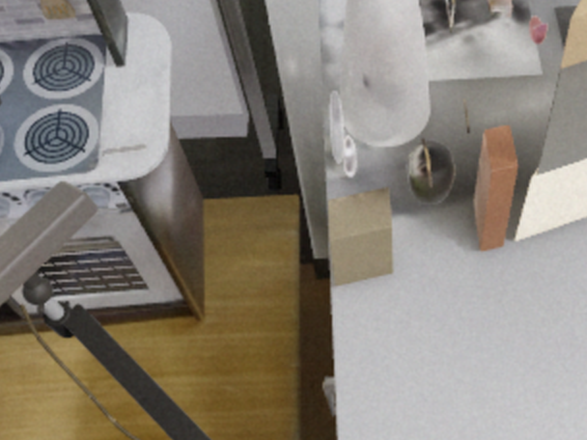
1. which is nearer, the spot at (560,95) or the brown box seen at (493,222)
The spot at (560,95)
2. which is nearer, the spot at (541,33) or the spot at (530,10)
The spot at (541,33)
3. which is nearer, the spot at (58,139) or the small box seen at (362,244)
The small box seen at (362,244)
